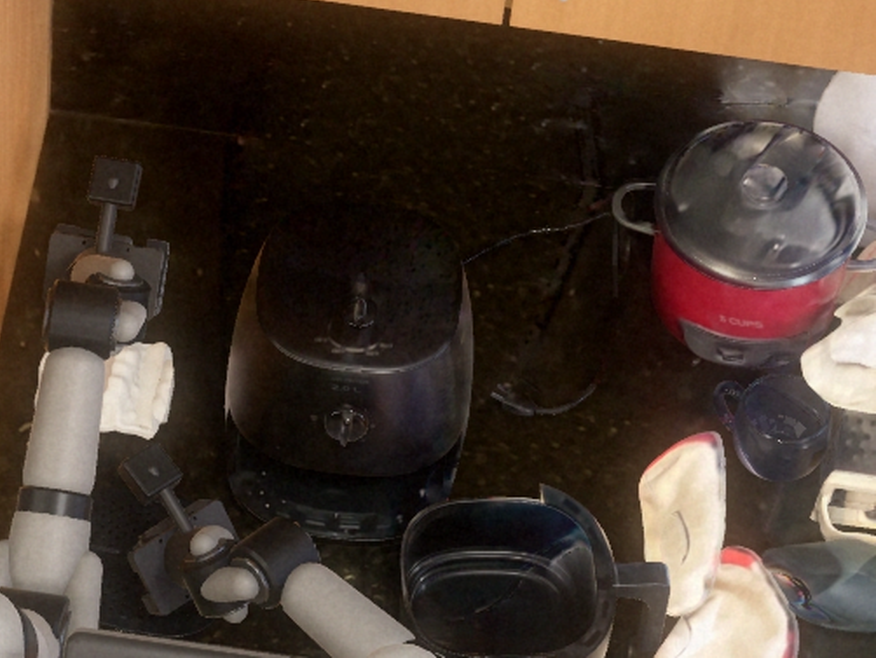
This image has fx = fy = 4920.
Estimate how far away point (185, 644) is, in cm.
376.2
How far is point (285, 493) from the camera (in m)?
4.543
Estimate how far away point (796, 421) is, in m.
4.637
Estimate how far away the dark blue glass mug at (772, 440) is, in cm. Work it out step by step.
Real size ≈ 10.1 cm
Opposite edges: (772, 373), (772, 481)
Size in pixels = 481 − 373 = 108 px
Distance = focal length × real size / size in pixels = 4920 × 10.1 / 108 = 460.1 cm
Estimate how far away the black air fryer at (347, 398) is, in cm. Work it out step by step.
Real size ≈ 32.0 cm
Opposite edges: (331, 545), (369, 202)
Size in pixels = √((369 − 331)² + (545 − 202)²) = 345 px
Distance = focal length × real size / size in pixels = 4920 × 32.0 / 345 = 456.3 cm
